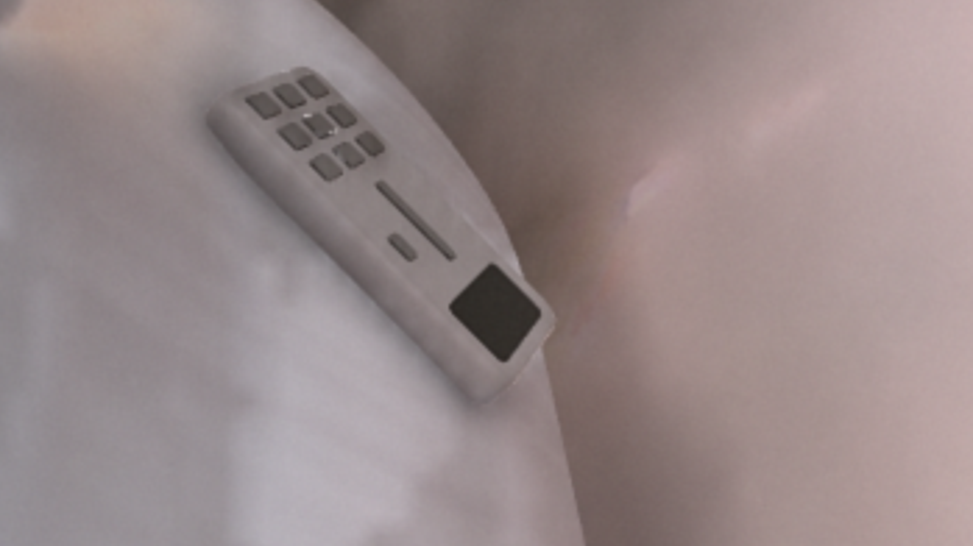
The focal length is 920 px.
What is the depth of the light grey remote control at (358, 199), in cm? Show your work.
Actual size ~ 14.9 cm
Edges: (244, 83), (524, 367)
Apparent size = sqrt((524 - 244)**2 + (367 - 83)**2) = 399 px
Distance from the camera = focal length * actual size / apparent size = 920 * 14.9 / 399 = 34.4 cm
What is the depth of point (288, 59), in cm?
40.6
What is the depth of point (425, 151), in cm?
44.7
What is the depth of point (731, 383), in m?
0.58
